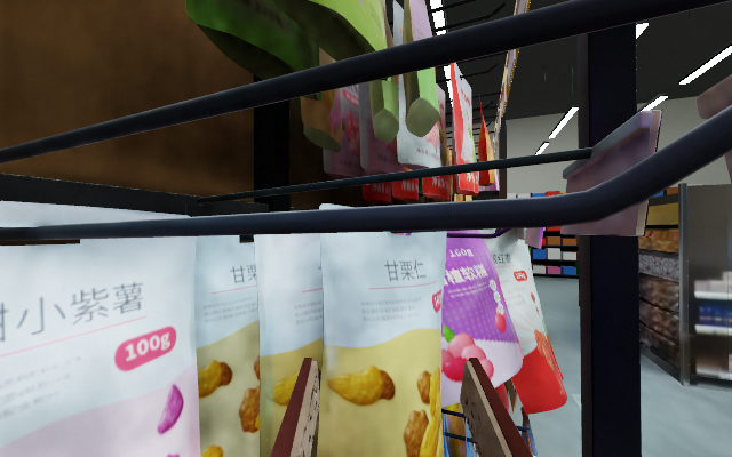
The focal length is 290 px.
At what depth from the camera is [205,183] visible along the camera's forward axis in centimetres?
28.2

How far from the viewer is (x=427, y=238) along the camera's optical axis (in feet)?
0.69

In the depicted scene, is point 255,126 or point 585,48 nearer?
point 585,48

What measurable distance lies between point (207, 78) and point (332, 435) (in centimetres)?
31.8

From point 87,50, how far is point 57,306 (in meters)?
0.19

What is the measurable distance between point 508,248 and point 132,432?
51.6 cm

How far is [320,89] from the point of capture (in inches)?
2.52

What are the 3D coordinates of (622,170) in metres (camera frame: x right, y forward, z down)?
(0.104, 0.119, -0.023)

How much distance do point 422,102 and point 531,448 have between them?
0.42 m

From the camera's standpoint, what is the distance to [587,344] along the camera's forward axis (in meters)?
0.24

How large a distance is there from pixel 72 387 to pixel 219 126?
0.827 feet

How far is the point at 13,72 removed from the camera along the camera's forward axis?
0.17 meters

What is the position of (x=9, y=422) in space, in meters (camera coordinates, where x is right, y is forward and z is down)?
(-0.113, 0.094, 0.062)

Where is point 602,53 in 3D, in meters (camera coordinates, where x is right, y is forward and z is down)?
(0.182, 0.227, -0.136)

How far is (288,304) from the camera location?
170 mm

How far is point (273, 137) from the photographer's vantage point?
1.098 feet

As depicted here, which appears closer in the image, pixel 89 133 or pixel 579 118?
pixel 89 133

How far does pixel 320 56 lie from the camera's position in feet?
1.07

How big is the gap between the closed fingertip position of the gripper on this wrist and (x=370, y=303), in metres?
0.05

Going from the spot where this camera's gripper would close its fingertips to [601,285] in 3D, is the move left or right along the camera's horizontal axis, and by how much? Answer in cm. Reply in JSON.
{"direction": "right", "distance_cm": 17.1}

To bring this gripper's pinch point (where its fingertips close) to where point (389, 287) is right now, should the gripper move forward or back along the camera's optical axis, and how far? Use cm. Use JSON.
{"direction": "forward", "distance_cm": 4.9}

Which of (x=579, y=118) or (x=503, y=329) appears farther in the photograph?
(x=503, y=329)

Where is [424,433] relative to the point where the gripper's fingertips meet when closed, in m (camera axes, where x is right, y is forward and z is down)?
(0.024, 0.043, 0.053)

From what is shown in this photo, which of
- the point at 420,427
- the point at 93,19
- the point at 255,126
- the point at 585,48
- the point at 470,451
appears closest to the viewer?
the point at 420,427

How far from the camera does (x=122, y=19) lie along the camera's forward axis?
217 mm

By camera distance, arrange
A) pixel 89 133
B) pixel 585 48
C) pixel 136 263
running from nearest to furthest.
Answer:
1. pixel 89 133
2. pixel 136 263
3. pixel 585 48

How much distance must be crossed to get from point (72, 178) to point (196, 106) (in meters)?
0.19
